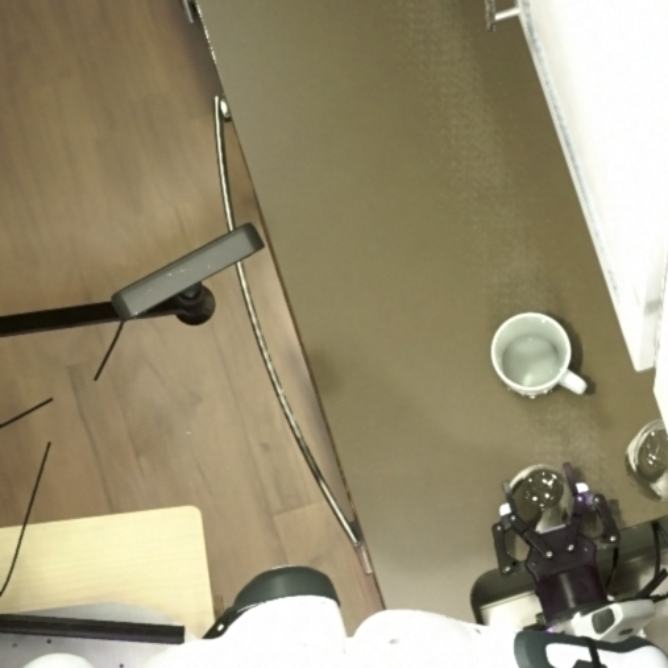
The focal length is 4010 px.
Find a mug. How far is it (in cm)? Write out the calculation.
Pixel: (534, 372)
Edges: (517, 315), (547, 393)
Size in the image = √((547 − 517)² + (393 − 315)²) = 84 px
Actual size ≈ 9.7 cm
Depth = focal length × actual size ÷ size in the image = 4010 × 9.7 ÷ 84 = 463.1 cm
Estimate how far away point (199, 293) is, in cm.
440.8
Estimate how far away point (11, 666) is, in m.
4.669
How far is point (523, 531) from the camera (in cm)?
447.0
